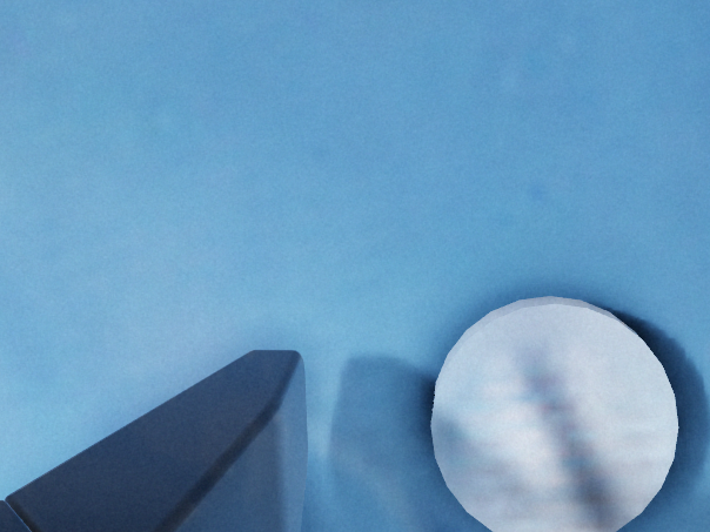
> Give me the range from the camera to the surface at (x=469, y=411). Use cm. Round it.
Depth: 11 centimeters.
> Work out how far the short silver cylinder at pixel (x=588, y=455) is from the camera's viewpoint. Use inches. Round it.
It's 4 inches away.
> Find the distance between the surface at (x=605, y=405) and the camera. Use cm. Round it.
11 centimeters.
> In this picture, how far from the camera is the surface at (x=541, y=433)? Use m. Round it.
0.11 meters, roughly.
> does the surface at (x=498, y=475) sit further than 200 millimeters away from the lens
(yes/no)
no
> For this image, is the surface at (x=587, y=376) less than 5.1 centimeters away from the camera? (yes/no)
no
